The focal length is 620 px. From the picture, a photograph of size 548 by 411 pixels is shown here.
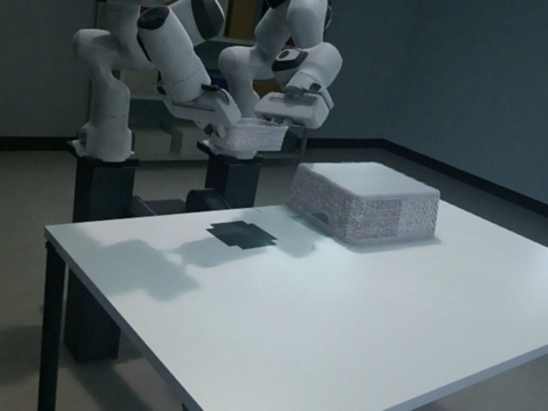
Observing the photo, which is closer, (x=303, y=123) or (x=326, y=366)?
(x=326, y=366)

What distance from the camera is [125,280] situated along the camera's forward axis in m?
1.184

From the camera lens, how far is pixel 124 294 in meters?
1.132

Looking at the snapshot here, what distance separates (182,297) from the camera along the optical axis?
1161 mm

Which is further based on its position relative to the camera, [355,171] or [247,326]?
[355,171]

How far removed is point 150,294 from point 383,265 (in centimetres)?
58.5

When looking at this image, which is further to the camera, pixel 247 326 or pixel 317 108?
pixel 317 108

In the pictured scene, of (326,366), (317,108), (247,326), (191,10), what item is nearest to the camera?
(326,366)

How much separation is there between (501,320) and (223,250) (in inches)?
24.14

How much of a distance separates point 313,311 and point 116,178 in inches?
39.93

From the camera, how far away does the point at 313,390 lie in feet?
3.144

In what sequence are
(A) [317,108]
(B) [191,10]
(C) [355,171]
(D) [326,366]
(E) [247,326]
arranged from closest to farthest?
(D) [326,366] < (E) [247,326] < (B) [191,10] < (A) [317,108] < (C) [355,171]

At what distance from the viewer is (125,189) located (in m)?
2.016

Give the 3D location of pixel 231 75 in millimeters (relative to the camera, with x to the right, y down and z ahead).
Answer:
(-145, -443, 2129)

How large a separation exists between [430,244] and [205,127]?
0.697 m

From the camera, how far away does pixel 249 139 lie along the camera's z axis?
4.568 feet

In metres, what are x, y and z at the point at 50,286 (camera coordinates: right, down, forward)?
(-0.478, 0.173, 1.336)

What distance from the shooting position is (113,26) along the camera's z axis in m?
1.760

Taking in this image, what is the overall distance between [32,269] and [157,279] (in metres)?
1.728

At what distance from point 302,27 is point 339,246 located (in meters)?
0.642

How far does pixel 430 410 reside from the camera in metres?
2.256

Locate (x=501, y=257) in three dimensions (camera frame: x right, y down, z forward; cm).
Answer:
(61.0, 13.9, 167.3)

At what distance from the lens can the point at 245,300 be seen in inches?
46.89
